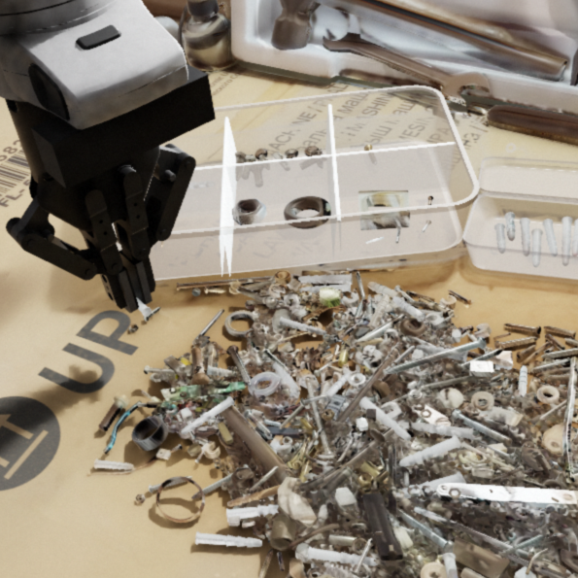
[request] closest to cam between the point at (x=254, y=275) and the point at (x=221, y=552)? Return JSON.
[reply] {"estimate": "point at (x=221, y=552)"}
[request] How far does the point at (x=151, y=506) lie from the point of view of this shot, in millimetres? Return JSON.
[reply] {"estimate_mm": 486}
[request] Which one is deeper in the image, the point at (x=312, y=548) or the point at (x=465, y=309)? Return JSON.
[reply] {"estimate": "point at (x=465, y=309)"}
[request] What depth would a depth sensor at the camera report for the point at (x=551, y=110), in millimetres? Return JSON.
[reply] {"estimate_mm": 780}
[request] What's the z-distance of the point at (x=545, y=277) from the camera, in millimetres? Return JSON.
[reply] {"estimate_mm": 626}
